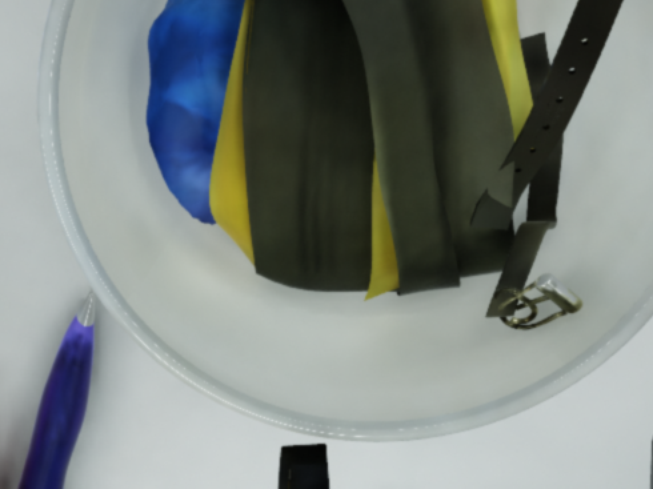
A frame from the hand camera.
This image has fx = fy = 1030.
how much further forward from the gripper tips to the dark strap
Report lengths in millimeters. 21 mm
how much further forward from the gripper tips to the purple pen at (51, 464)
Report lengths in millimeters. 79 mm
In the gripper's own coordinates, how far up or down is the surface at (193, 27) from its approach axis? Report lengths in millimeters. Up: 74 mm
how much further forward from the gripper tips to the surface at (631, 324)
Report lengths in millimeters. 14 mm
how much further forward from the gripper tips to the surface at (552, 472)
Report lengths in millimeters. 94 mm
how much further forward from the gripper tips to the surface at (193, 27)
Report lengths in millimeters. 42 mm
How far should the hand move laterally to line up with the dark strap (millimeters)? Right: 17 mm
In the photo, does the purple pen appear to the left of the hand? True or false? True
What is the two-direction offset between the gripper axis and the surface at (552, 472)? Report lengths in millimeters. Right: 38 mm; down: 39 mm
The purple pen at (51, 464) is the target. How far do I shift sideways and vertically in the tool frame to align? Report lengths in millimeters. Left: 89 mm; down: 31 mm
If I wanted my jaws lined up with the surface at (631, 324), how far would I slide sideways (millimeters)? Right: 28 mm
